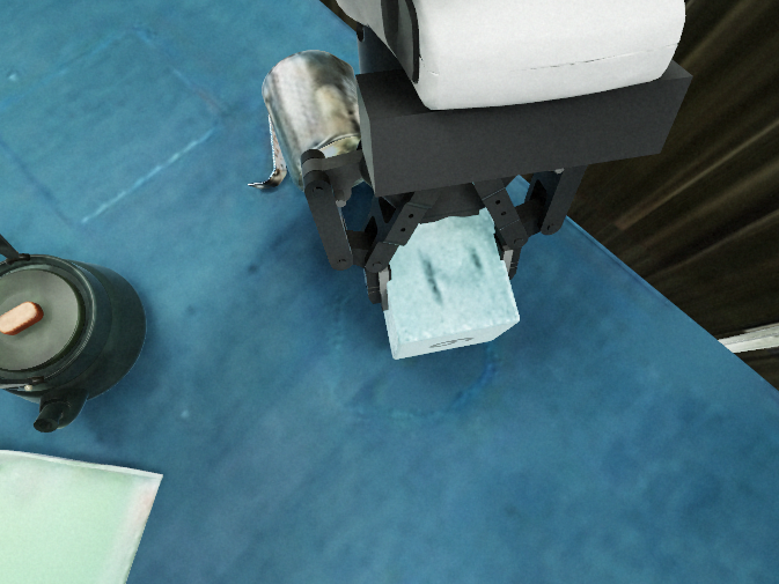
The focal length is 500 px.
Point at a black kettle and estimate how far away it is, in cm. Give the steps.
Position in the image: (104, 359)
Edges: (7, 391), (58, 257)
Apparent span = √((58 − 7)² + (391 − 257)²) = 143 px
True span ≈ 7.9 cm
Depth = focal length × true span / apparent span = 500 × 7.9 / 143 = 27.6 cm
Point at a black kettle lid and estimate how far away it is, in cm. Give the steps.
Position in the image: (46, 324)
Edges: (26, 269), (35, 370)
Apparent span = √((35 − 26)² + (370 − 269)²) = 101 px
True span ≈ 6.0 cm
Depth = focal length × true span / apparent span = 500 × 6.0 / 101 = 29.7 cm
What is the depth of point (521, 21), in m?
0.111
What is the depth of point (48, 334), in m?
0.285
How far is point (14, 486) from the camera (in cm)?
31.7
